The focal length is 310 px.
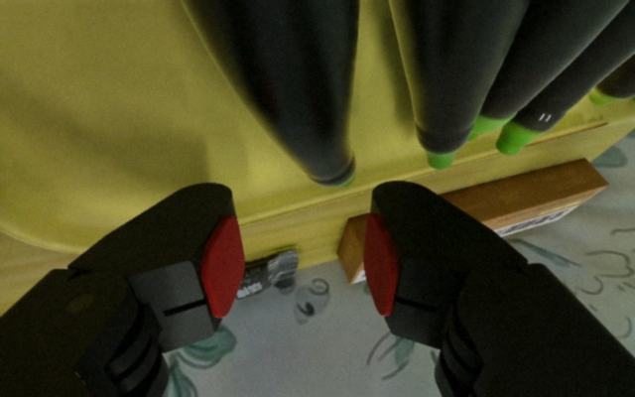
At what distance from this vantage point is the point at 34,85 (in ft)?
0.317

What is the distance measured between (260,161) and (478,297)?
11.8 centimetres

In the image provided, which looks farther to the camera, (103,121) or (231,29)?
(103,121)

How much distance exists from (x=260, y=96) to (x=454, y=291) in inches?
3.12

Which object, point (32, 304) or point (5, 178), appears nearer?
point (32, 304)

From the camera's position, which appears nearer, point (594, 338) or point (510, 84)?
point (594, 338)

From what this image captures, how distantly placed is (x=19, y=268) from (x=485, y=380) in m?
0.230

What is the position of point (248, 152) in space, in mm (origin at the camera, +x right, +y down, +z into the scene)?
(-34, -23, 152)

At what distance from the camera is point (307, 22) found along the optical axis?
0.063m

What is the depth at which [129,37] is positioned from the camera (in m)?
0.094

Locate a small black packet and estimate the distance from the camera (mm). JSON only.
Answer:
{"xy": [266, 273], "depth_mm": 264}

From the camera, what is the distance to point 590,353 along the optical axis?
0.064 meters

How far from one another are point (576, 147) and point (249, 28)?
36.1 cm

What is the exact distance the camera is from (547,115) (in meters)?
0.158

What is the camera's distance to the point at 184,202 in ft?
0.385

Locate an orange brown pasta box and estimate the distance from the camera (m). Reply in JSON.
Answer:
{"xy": [556, 184], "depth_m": 0.307}

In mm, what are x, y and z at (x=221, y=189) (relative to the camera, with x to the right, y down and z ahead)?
(-39, -4, 126)

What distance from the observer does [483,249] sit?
0.094 metres

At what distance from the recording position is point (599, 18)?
9.8 cm
